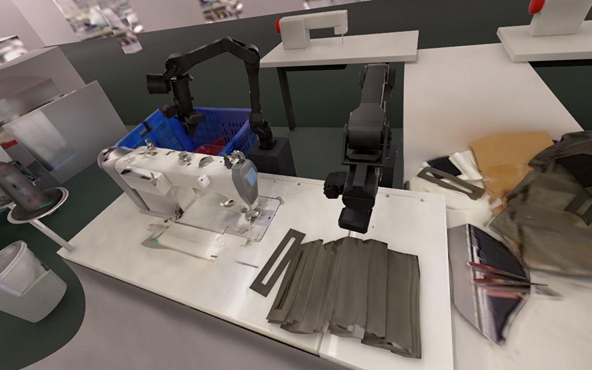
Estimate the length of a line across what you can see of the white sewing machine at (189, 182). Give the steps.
Real size: about 58.7 cm
Endpoints: (101, 163), (280, 202)
Apparent size = sqrt((280 - 101)^2 + (202 - 163)^2) = 183 px
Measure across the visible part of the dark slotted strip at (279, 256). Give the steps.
Real size: about 20.3 cm
Endpoints: (257, 293), (296, 230)
Apparent size = sqrt((296 - 257)^2 + (293 - 230)^2) = 74 px
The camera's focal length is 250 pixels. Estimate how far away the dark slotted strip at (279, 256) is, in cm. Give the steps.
Depth = focal length * real size / apparent size = 250 * 20.3 / 74 = 68.6 cm
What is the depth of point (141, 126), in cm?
145.0
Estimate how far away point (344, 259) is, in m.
0.617
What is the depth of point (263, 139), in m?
1.068
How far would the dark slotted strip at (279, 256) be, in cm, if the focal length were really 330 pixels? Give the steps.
Depth = focal length * real size / apparent size = 330 * 20.3 / 74 = 90.5 cm
